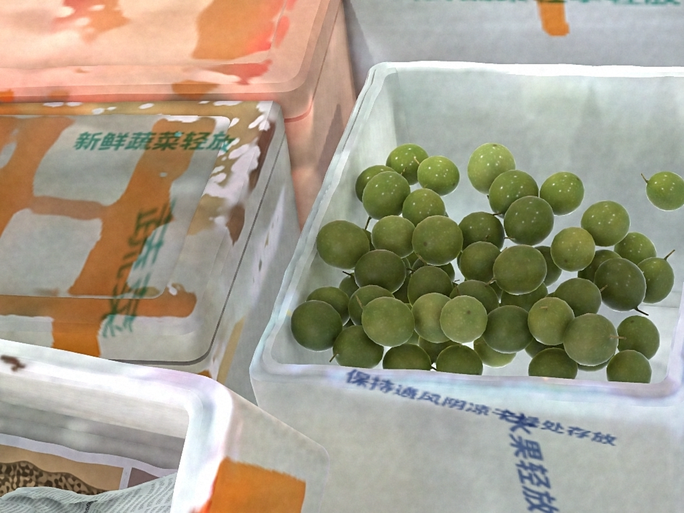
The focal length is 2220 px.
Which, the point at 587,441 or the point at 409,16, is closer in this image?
the point at 587,441

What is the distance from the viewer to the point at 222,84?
8.703ft

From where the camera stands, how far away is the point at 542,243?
9.529ft

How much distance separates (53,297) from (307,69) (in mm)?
467

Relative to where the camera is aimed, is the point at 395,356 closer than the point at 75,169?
Yes

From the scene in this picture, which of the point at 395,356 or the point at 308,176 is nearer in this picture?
the point at 395,356

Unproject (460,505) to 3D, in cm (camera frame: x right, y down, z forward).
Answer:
(13.0, 27.2, 243.2)

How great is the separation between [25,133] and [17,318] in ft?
1.174

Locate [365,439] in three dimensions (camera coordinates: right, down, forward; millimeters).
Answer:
(25, 197, 2396)

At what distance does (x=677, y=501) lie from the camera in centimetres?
234.6

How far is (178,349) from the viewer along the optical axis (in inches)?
92.31

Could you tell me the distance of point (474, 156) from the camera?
2605 mm

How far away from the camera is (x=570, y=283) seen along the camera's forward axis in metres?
2.412

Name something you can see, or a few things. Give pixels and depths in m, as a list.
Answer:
- round green fruit (545, 330): 2.351 m

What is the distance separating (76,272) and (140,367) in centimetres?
64.6

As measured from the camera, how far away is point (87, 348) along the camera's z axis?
236.8 cm

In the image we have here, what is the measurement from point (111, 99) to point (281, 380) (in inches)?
19.52

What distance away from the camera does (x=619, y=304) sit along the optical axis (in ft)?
8.032
